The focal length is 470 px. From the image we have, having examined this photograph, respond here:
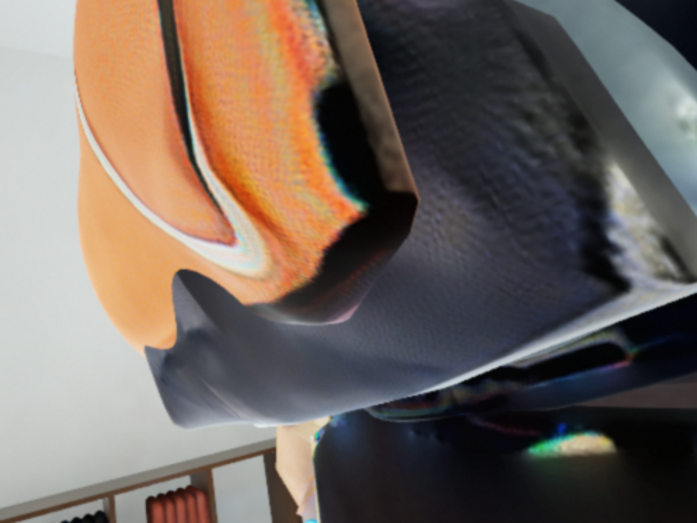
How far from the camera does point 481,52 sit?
0.087 m

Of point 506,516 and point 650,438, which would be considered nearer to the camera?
point 650,438

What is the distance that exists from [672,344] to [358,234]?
117 mm

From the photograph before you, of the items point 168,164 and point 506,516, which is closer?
point 168,164

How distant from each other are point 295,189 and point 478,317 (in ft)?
0.164

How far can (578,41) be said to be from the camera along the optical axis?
103 millimetres

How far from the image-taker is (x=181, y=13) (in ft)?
0.268

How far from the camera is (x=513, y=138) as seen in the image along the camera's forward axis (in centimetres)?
8.4

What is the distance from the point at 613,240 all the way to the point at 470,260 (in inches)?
0.94

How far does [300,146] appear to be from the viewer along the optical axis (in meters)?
0.064

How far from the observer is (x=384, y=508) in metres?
0.266

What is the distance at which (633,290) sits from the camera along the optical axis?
0.079 m

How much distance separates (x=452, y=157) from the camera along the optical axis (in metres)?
0.088

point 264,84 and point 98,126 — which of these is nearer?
point 264,84

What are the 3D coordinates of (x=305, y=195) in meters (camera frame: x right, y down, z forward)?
(-0.006, -0.009, 0.066)

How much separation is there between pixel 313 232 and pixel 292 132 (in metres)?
0.015

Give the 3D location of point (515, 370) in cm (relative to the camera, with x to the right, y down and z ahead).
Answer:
(6.4, 4.2, 18.1)
